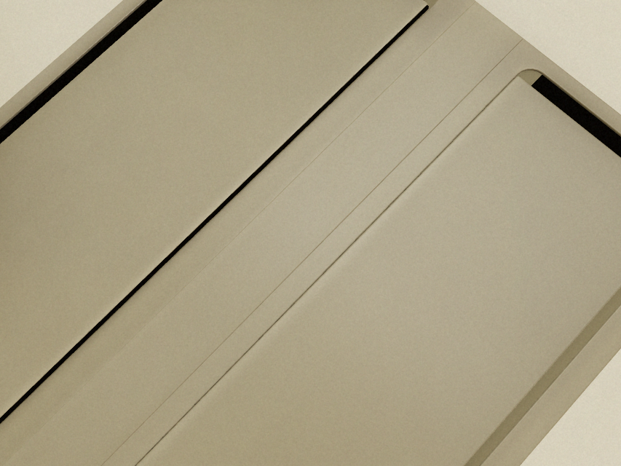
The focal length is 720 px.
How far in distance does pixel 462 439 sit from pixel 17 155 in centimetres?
26.2

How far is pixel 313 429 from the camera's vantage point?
331mm

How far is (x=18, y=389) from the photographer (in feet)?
1.119

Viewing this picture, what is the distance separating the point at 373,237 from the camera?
0.354 meters

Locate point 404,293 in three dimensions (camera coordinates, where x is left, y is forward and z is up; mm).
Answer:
(-45, 346, -29)

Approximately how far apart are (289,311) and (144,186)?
98mm

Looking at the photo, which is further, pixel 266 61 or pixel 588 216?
pixel 266 61

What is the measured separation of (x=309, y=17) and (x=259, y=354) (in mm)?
181

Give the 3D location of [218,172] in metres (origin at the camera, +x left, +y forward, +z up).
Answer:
(0.047, 0.366, 0.031)

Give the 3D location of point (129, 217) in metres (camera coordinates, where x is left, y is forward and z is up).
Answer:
(0.091, 0.361, 0.008)

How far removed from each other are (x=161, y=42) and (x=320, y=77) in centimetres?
8.8

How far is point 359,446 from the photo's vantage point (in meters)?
0.329

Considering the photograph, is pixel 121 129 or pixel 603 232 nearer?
pixel 603 232

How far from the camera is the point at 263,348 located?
1.122 ft

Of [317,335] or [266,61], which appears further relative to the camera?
[266,61]

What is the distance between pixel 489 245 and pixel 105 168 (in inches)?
7.76

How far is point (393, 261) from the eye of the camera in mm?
351

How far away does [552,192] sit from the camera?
35.7 cm

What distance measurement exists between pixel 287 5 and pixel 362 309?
0.170 metres

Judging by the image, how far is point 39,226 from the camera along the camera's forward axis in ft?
1.187

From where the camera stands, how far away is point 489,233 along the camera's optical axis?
1.156 feet
